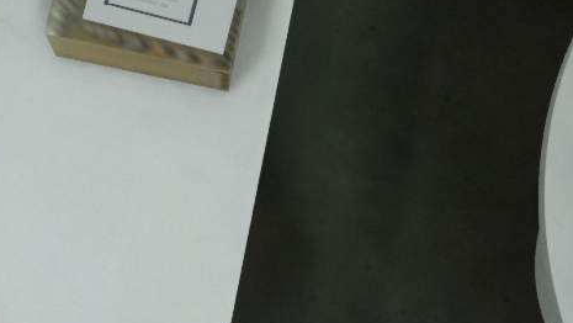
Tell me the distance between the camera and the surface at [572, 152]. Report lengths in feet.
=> 4.1 ft.
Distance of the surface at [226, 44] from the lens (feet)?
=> 3.8 ft.
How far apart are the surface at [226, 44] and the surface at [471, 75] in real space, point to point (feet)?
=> 3.2 ft.
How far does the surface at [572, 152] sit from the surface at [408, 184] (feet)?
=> 2.5 ft.
